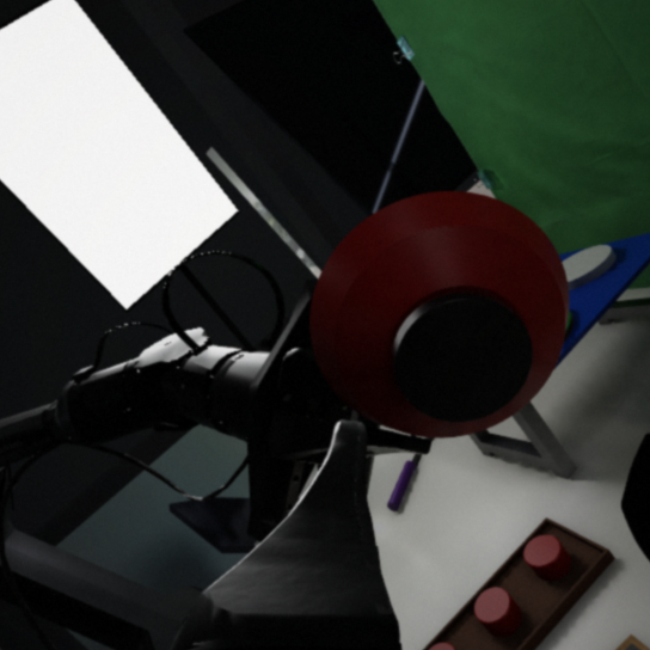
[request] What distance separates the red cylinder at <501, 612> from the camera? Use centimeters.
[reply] roughly 43.3 cm
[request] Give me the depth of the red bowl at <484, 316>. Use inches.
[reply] roughly 6.4 in
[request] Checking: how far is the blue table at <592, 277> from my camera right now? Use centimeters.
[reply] roughly 62.4 cm
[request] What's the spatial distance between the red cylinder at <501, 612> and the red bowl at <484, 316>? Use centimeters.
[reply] roughly 38.4 cm
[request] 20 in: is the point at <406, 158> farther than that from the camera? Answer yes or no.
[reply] yes
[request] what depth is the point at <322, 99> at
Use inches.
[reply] roughly 43.2 in
